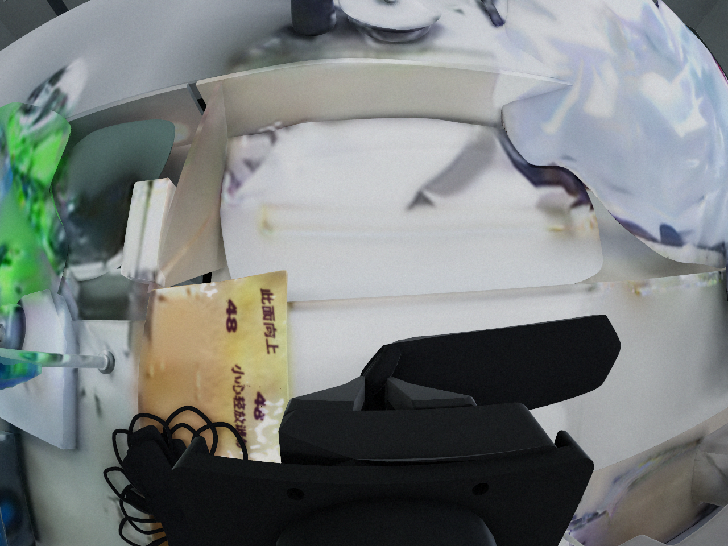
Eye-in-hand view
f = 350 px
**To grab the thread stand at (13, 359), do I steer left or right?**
Left, no doubt.

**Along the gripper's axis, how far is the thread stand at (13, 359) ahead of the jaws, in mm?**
About 23 millimeters.

